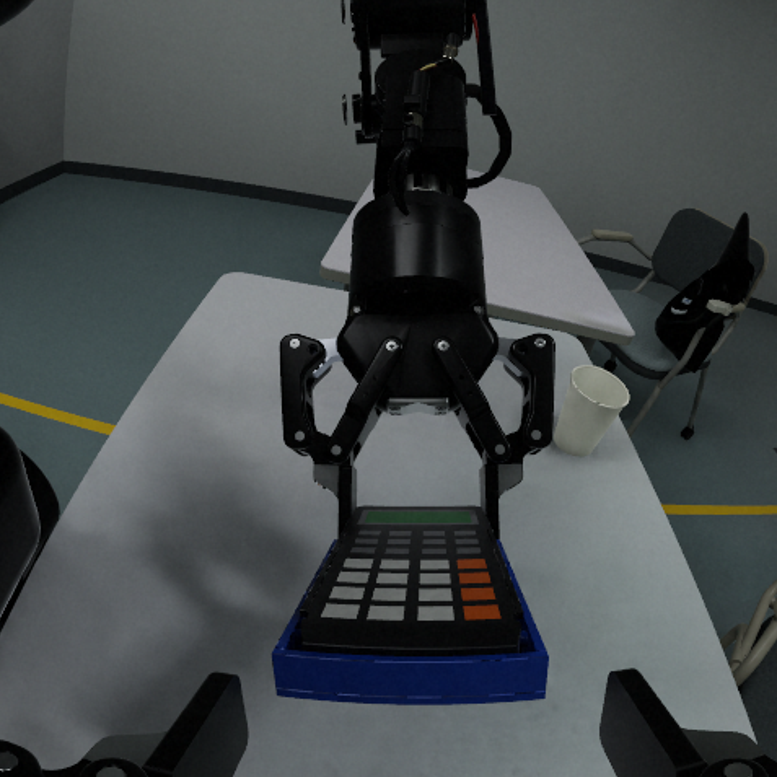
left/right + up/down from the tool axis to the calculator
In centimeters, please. 0.4 cm left, 0.8 cm up
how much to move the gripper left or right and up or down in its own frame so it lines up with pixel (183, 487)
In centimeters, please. 21.6 cm left, 3.3 cm down
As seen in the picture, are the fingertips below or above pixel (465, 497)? below
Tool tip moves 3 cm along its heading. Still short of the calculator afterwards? yes
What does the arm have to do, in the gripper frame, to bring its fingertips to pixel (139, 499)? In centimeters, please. 24.9 cm left, 4.2 cm down, 29.7 cm forward
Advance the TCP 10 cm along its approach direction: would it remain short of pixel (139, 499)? yes
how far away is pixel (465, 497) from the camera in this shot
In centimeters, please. 49.7 cm
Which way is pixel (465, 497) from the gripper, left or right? right
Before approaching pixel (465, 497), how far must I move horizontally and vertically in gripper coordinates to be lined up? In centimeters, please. 4.1 cm right, 5.1 cm down
